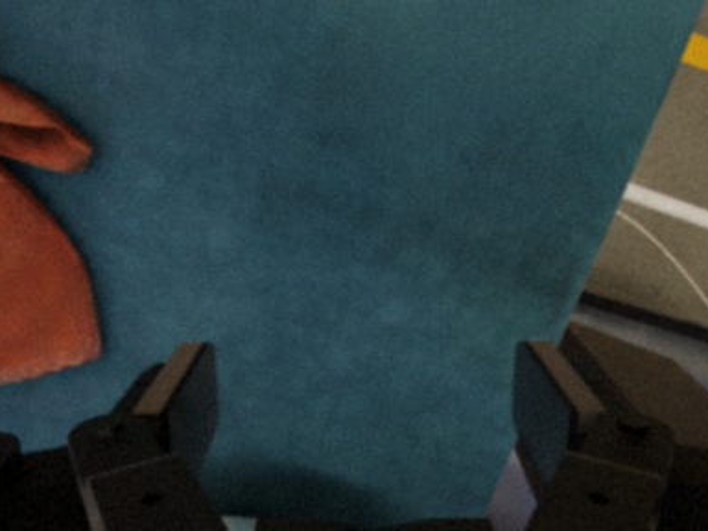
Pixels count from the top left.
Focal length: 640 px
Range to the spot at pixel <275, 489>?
It's roughly 0.369 m from the lens.
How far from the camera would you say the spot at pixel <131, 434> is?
Depth: 0.104 m.
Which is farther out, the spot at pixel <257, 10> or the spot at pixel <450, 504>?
The more distant is the spot at pixel <450, 504>.
